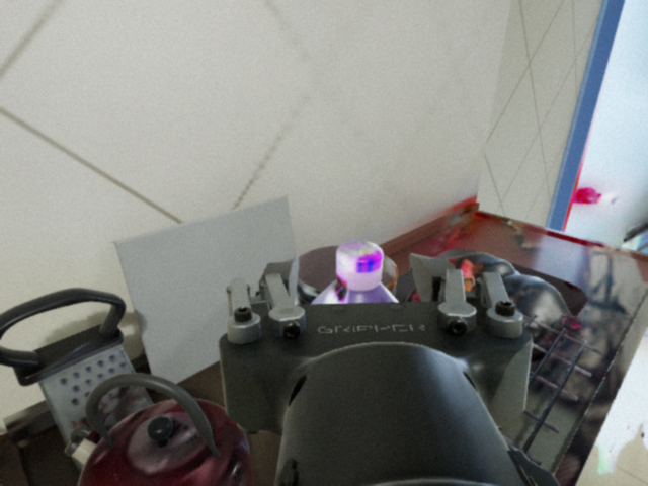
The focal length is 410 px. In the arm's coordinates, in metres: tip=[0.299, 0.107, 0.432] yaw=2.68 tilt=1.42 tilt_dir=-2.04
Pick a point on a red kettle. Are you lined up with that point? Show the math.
Red kettle: pixel (97, 468)
Where the gripper would land if lowered vertically: below the image
Error right in the image ≈ -0.239 m
Error up in the image ≈ 0.062 m
Image right, in the arm's axes = (cos(yaw), sin(yaw)) = (cos(2.68), sin(2.68)) = (-0.895, 0.445)
Image up, in the arm's axes = (-sin(yaw), cos(yaw)) = (-0.445, -0.895)
Move = error right · image right + error up · image up = -0.239 · (-0.895, 0.445) + 0.062 · (-0.445, -0.895) = (0.186, -0.162) m
Goal = tip + move = (0.299, 0.107) + (0.186, -0.162) = (0.485, -0.055) m
Distance to move = √(0.186² + (-0.162)²) = 0.247 m
Lined up (within 0.02 m)? 0.247 ≥ 0.02, so no
